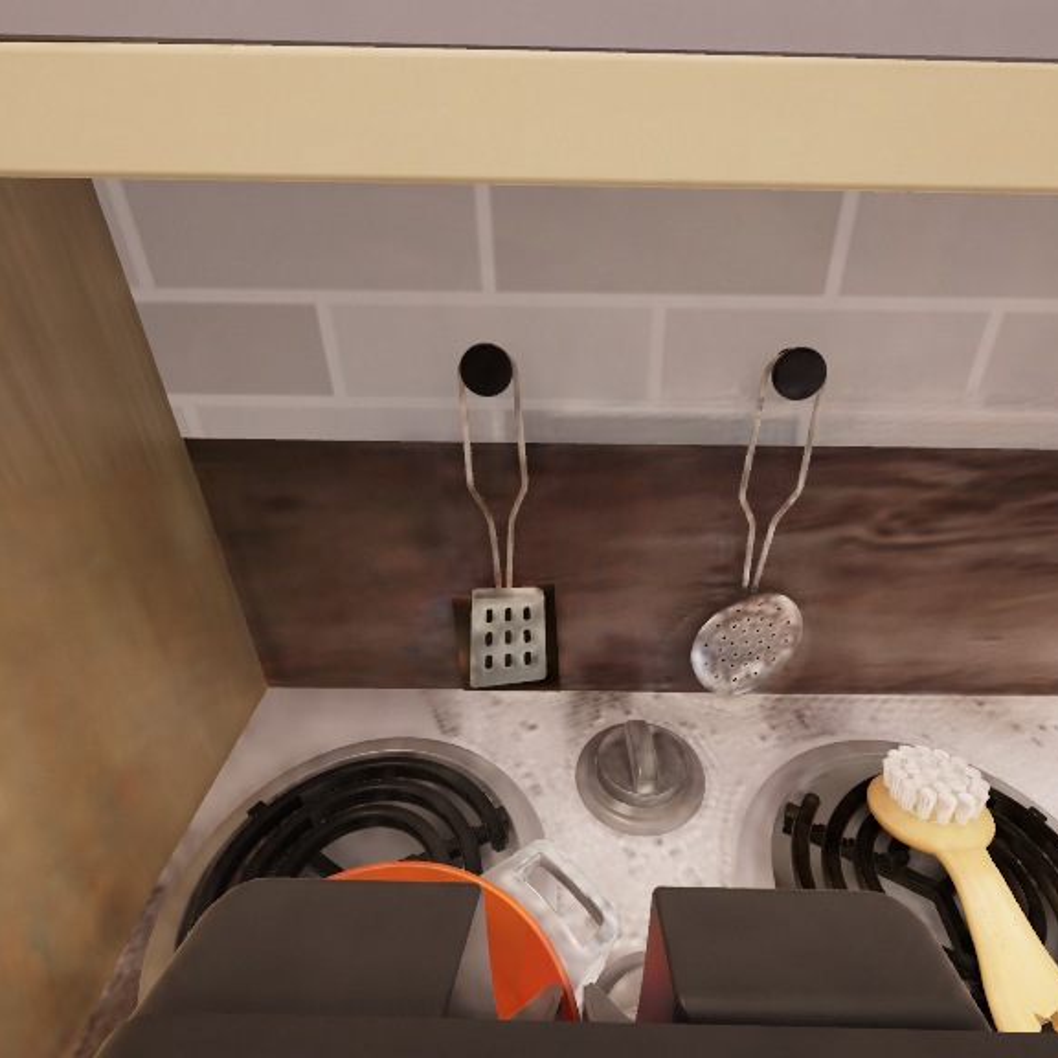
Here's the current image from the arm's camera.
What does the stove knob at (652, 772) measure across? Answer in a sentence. The real-world width of the stove knob at (652, 772) is close to 37 mm.
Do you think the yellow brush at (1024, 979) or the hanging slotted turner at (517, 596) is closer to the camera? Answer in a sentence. In the depth comparison of the yellow brush at (1024, 979) and the hanging slotted turner at (517, 596), the closer one is the yellow brush.
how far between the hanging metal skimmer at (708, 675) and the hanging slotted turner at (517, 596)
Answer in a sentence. From the hanging metal skimmer at (708, 675) to the hanging slotted turner at (517, 596) it is 90 mm.
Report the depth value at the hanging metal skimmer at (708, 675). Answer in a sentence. From where the picture was taken, the hanging metal skimmer at (708, 675) is about 283 mm away.
